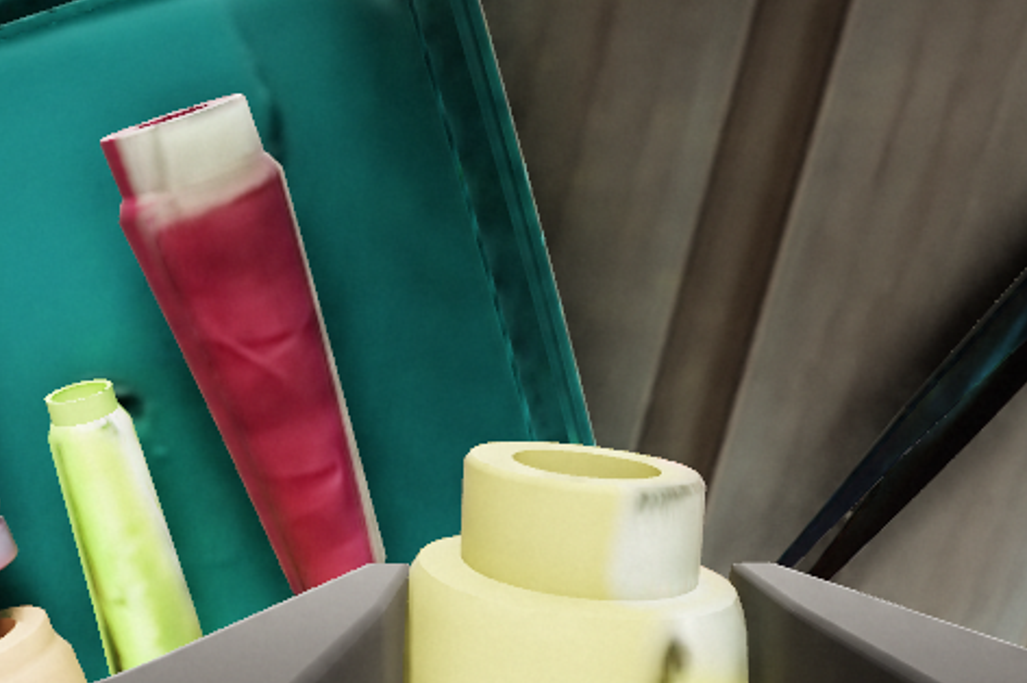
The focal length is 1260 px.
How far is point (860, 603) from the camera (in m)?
0.059
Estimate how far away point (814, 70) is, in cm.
14.2
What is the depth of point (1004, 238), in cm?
14.8
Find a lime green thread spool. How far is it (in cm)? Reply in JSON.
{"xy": [99, 433], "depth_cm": 13.3}
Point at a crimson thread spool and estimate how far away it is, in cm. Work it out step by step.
Pixel: (216, 277)
Endpoints: (191, 369), (324, 319)
Apparent span = sqrt((324 - 191)^2 + (369 - 319)^2) = 142 px
Physical span ≈ 1.4 cm
Distance = focal length * physical span / apparent span = 1260 * 1.4 / 142 = 12.4 cm
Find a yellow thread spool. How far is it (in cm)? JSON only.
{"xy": [573, 579], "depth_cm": 6.6}
